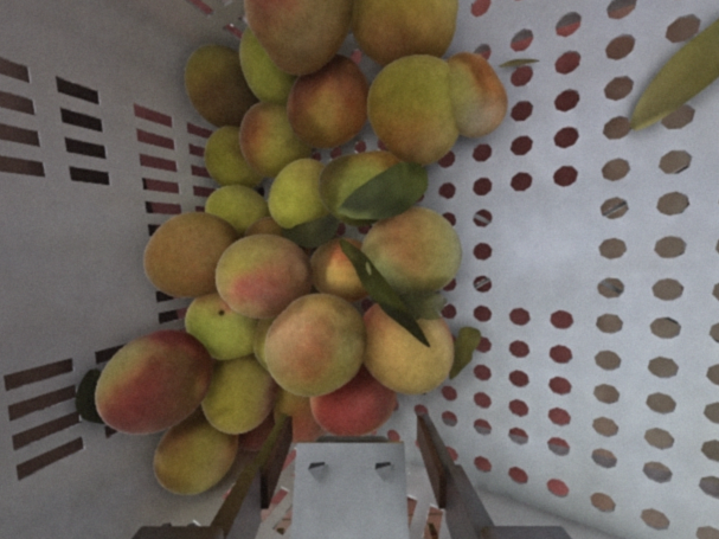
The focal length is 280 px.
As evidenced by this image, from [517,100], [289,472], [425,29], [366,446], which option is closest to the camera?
[366,446]

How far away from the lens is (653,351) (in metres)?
0.145

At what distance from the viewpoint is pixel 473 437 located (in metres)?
0.193

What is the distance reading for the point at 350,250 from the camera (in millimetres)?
168

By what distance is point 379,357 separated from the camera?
0.156 metres

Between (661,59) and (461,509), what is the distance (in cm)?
21.5

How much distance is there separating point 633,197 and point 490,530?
0.532 feet

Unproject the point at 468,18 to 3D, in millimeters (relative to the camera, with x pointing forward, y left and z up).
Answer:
(170, -65, 150)

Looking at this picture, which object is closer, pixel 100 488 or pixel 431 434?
pixel 431 434

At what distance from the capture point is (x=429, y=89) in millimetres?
145

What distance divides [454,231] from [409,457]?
17.8 cm

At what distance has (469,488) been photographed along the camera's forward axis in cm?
10.8

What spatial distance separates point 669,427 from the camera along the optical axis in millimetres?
145

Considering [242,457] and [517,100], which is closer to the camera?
[517,100]

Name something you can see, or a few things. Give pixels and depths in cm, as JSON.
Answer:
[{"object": "peach", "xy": [409, 89], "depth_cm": 14.4}, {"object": "reddish fruit", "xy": [180, 366], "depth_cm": 16.7}]

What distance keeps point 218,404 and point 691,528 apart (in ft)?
0.881

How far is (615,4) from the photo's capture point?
149mm

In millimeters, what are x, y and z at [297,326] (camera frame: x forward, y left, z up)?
(143, 31, -29)
